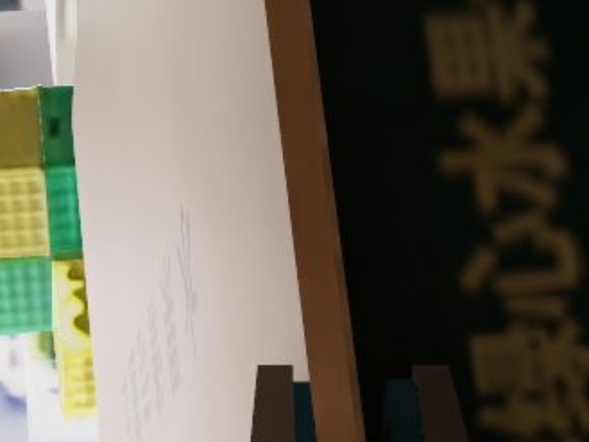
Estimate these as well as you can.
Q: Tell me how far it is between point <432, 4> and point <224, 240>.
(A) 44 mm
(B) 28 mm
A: A
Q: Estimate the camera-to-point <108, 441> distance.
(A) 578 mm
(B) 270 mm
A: A
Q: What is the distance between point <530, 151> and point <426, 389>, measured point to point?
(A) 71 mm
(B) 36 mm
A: A
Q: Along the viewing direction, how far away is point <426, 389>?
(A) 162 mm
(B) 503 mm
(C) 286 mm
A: A
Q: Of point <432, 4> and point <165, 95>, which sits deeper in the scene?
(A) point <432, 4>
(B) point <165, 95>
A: B
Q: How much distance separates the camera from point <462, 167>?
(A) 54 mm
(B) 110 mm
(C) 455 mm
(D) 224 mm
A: D
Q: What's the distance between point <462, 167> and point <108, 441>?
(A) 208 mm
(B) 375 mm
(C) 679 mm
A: B
